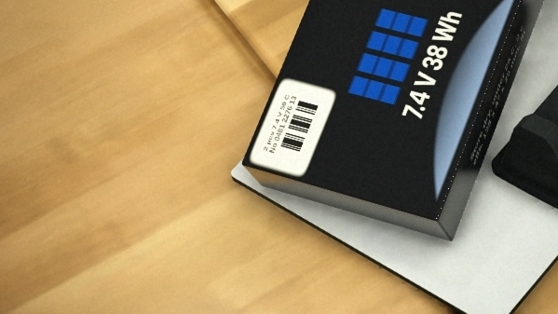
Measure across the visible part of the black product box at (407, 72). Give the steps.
Actual size ≈ 13.4 cm
Edge pixels: (296, 30), (502, 109)
Size in the image = √((502 - 296)² + (109 - 30)²) = 221 px
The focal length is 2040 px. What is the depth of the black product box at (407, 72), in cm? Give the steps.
Distance = focal length × actual size / size in the image = 2040 × 13.4 / 221 = 123.7 cm
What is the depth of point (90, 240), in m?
1.233
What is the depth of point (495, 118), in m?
1.201
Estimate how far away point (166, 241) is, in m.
1.225
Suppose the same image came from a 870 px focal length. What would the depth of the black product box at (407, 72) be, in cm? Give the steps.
Distance = focal length × actual size / size in the image = 870 × 13.4 / 221 = 52.8 cm
